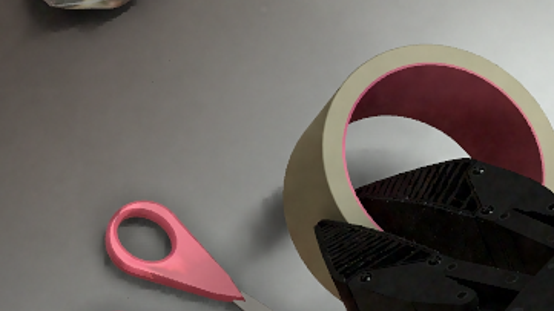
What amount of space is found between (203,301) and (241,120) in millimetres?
77

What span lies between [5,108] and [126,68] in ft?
0.169

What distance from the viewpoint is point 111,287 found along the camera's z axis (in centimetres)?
97.9

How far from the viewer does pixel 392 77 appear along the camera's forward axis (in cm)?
92.8

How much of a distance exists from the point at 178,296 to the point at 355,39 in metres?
0.132

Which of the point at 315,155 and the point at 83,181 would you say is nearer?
the point at 315,155

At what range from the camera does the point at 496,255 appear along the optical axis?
2.851 feet

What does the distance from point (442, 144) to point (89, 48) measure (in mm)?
147

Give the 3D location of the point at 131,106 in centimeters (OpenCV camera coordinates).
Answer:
(-5.8, -1.9, 100.5)

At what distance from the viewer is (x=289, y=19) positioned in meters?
1.026

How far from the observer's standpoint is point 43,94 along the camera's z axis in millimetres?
1002

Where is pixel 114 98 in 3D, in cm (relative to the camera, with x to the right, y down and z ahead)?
(-6.5, -2.3, 100.5)

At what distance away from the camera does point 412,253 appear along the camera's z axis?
0.858 m

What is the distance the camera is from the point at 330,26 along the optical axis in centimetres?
102.7

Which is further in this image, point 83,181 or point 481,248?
point 83,181

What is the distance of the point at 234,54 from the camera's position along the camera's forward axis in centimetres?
101.8

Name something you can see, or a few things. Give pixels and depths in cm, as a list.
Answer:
- tape roll (405, 80): 93.8 cm
- pink handled scissors (177, 271): 97.5 cm

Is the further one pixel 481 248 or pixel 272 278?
pixel 272 278
